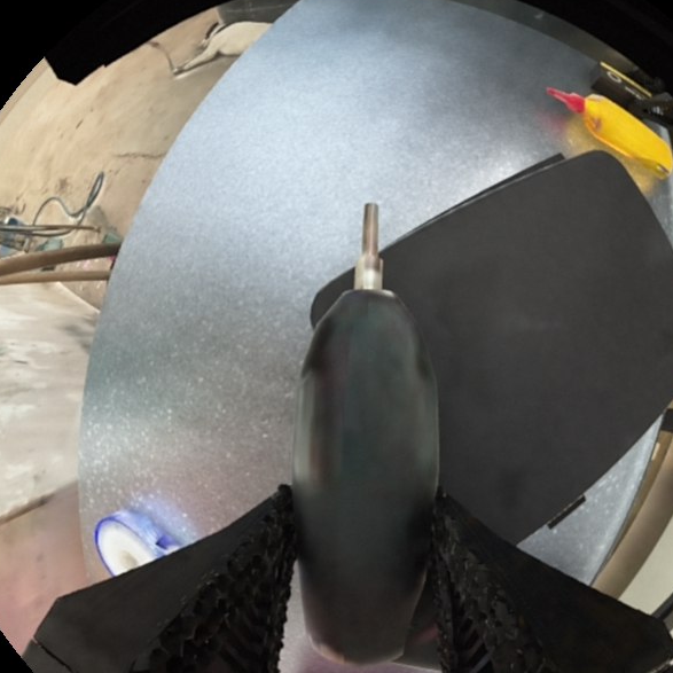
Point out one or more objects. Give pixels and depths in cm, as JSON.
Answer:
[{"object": "yellow bottle", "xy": [657, 158], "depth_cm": 16.0}, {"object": "wooden poles", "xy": [63, 253], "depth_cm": 33.7}, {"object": "small black carton", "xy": [597, 90], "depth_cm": 19.7}]

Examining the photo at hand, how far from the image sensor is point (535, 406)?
12.7 centimetres

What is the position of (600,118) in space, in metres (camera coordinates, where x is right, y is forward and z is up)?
(0.232, 0.171, 0.218)

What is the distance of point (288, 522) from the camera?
76mm

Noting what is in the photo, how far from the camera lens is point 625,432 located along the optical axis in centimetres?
11.7

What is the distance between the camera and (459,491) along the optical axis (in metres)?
0.128

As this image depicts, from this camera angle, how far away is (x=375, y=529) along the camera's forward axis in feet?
0.212

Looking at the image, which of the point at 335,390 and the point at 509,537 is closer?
the point at 335,390

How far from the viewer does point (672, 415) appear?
0.403 m

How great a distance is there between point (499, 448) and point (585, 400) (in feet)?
0.182

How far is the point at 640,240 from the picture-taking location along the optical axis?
125mm

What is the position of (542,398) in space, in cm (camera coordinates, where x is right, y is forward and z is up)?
(9.9, 12.7, -2.8)

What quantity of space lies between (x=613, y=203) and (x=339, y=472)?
0.214m

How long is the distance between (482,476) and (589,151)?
217 mm

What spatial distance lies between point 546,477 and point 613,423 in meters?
0.052

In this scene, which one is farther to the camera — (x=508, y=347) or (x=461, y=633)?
(x=508, y=347)

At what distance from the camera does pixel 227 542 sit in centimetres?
5.0
